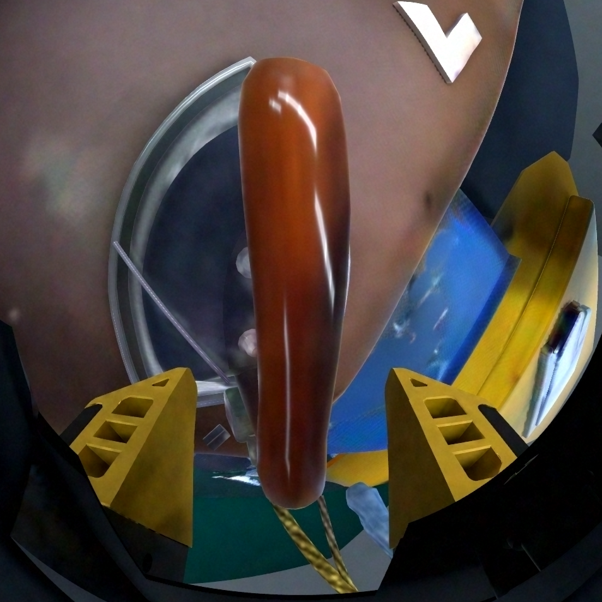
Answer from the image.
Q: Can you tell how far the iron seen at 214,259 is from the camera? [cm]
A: That's 12.5 cm.
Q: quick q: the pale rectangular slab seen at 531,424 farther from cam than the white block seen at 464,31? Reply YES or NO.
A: YES.
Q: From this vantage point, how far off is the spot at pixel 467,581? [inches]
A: Roughly 0.6 in.
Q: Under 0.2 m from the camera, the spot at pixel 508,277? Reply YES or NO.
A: NO.
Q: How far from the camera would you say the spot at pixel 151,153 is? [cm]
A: About 12.1 cm.
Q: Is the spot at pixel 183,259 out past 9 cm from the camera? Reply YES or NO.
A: YES.
